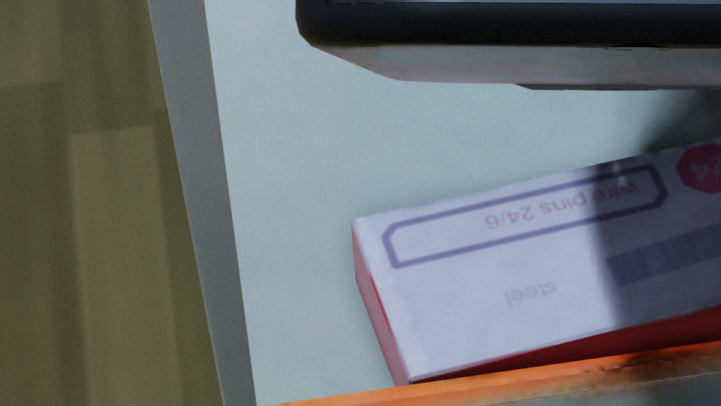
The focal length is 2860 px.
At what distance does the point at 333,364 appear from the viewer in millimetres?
457

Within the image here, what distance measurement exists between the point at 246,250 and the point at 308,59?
47 millimetres

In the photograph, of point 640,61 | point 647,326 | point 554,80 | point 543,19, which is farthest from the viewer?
point 647,326

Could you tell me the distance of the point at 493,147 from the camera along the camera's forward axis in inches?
19.25

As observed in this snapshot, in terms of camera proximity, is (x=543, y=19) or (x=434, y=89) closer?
(x=543, y=19)

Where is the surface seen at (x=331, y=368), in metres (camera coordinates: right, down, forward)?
(-0.005, 0.026, 0.456)

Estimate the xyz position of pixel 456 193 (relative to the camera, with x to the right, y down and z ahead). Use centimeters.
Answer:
(1.6, -0.2, 48.2)

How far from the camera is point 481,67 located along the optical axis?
10.67 inches

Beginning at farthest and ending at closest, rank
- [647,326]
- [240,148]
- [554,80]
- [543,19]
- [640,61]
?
[240,148] → [647,326] → [554,80] → [640,61] → [543,19]

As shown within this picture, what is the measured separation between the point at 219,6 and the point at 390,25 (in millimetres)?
301

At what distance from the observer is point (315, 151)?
491 mm

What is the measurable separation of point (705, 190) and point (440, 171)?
5.0 cm

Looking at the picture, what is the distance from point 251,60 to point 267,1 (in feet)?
0.05

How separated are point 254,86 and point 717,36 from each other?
0.29 metres

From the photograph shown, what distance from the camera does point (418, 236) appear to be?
0.46 m

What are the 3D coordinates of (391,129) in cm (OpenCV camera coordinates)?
(0.5, -1.3, 49.3)

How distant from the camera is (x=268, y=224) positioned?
1.572 ft

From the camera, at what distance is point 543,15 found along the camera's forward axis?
0.22 meters

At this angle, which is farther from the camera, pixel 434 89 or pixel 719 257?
pixel 434 89

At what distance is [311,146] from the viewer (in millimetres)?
491

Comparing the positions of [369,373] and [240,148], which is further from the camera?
[240,148]

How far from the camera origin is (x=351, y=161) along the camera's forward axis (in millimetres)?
488

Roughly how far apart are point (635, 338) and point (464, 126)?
66 millimetres
